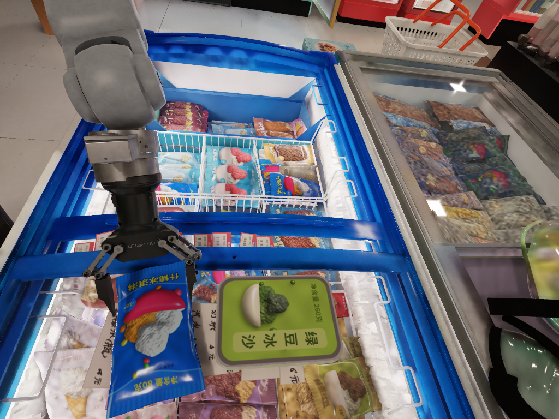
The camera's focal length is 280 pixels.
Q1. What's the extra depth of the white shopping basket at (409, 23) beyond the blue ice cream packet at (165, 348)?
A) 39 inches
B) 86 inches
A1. A) 39 inches

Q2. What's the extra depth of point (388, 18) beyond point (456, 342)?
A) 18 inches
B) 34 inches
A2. B) 34 inches

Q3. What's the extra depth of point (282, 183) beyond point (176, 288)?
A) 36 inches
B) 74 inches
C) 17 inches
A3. C) 17 inches

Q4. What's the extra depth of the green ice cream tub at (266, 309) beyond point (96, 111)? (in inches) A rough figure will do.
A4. 5 inches.

